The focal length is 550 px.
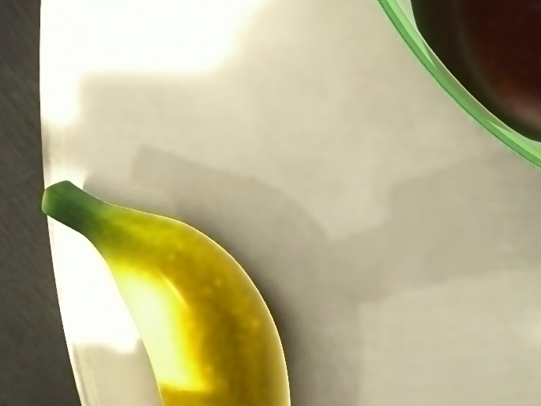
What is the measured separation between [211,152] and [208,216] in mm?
20

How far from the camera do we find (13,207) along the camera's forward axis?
4.293ft

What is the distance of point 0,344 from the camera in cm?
141.2

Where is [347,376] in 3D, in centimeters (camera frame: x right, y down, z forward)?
(2.6, 5.9, 18.4)

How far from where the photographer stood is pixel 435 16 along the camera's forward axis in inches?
2.97

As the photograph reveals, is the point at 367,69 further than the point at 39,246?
No

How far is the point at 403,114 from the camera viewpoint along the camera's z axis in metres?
0.160

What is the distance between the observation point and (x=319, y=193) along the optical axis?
0.549 feet

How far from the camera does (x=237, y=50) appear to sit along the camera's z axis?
158 millimetres

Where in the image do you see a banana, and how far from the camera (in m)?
(197, 347), 0.142 m

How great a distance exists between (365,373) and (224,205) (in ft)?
0.245

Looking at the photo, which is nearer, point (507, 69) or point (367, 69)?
point (507, 69)

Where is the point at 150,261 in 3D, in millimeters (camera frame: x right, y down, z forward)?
(-31, 15, 141)

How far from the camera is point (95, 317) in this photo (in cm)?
18.3

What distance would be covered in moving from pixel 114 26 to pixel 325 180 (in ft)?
0.245

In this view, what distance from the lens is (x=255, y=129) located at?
0.536 ft

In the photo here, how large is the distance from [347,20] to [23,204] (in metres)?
1.299

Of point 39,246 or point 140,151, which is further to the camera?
point 39,246
